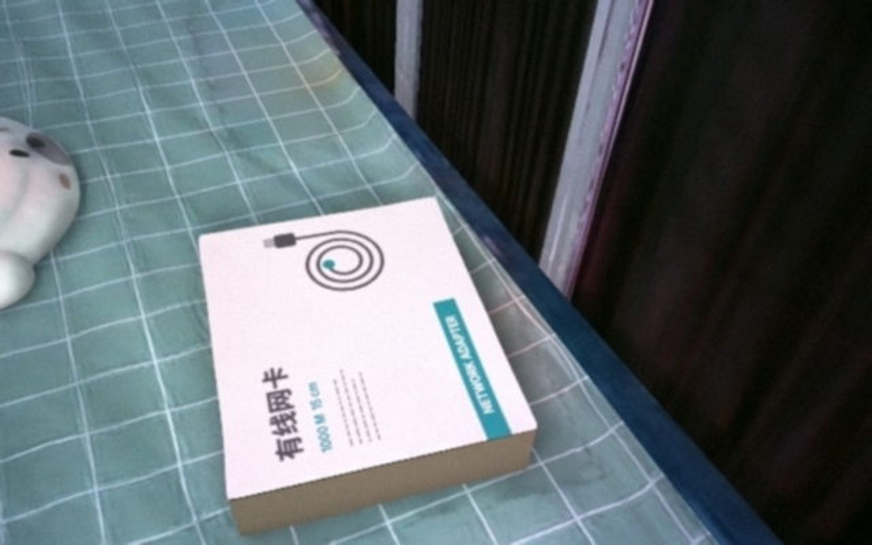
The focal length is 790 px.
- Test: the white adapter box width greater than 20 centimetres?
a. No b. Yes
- a.
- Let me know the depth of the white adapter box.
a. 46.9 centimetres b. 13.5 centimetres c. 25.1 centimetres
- a.
